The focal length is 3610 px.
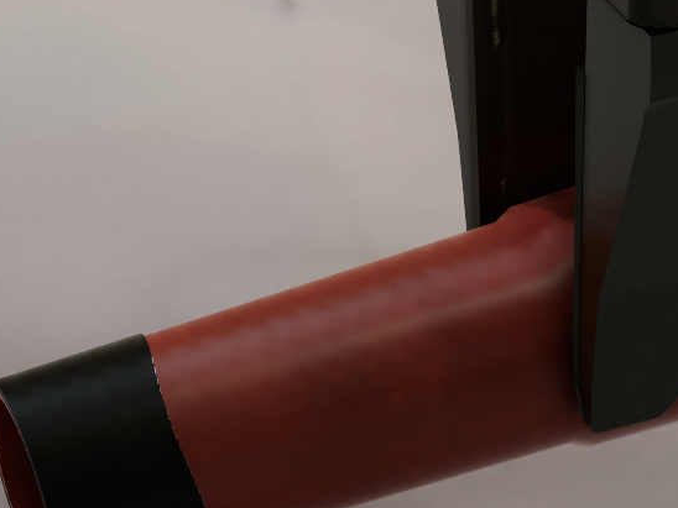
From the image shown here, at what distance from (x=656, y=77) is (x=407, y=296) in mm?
70

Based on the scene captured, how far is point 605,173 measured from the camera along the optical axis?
0.53 m

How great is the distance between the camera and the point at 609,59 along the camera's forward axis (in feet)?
1.69

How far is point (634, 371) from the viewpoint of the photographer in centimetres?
55.1

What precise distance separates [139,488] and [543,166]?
0.09m

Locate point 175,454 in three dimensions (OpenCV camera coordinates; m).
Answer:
(-0.025, 0.030, 0.539)

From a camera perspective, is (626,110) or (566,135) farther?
(566,135)

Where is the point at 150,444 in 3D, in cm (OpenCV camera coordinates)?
(-2.8, 2.8, 53.9)

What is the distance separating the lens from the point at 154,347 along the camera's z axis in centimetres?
54.9

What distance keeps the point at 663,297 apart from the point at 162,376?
0.251 feet

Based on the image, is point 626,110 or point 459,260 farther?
point 459,260

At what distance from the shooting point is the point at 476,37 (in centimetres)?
56.7

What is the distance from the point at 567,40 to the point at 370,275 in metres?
0.05

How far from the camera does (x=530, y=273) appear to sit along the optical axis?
557 mm

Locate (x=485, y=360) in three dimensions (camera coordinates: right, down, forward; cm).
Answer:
(2.2, 1.6, 55.2)

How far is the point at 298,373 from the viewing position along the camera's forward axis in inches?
21.49

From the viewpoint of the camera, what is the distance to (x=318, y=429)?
0.55m

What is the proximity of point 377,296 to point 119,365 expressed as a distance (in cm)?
4.2

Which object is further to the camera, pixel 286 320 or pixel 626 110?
pixel 286 320

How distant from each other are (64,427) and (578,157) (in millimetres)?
86

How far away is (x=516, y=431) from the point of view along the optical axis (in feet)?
1.83
